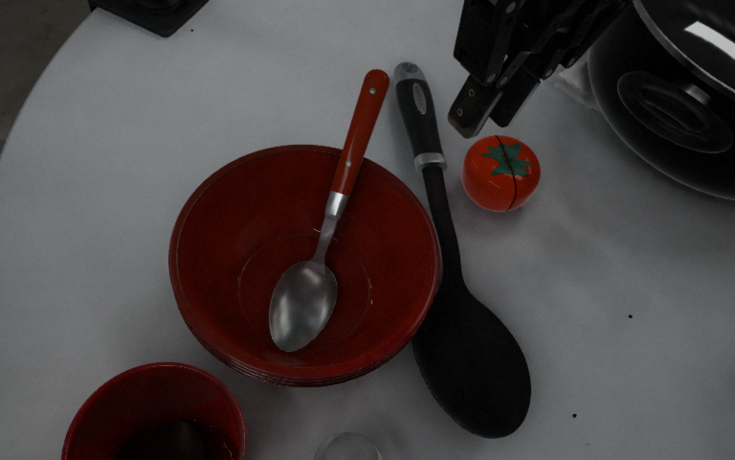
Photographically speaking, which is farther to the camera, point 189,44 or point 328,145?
point 189,44

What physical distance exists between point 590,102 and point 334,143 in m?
0.236

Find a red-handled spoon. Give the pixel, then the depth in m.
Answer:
[295, 305], 0.445 m

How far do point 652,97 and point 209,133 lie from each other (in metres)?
0.328

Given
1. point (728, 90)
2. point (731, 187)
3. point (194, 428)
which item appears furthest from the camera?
point (731, 187)

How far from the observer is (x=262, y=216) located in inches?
18.39

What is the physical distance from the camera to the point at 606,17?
1.278ft

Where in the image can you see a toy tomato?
(530, 166)

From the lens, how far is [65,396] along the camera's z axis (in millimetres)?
419

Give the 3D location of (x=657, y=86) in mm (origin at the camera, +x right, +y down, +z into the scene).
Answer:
(190, -94, 445)

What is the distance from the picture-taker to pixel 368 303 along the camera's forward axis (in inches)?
17.84

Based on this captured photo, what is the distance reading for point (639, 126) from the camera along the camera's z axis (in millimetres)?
519

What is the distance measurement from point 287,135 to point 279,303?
0.540 feet

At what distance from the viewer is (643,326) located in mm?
490

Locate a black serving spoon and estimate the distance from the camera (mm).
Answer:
[467,388], 440 mm

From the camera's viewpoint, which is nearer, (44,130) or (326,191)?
(326,191)

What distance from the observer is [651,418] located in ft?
1.485

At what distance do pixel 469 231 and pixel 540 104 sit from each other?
0.157m

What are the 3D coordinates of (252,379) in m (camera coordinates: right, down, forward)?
(-0.074, 0.096, 0.437)

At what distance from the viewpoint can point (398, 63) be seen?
608 millimetres
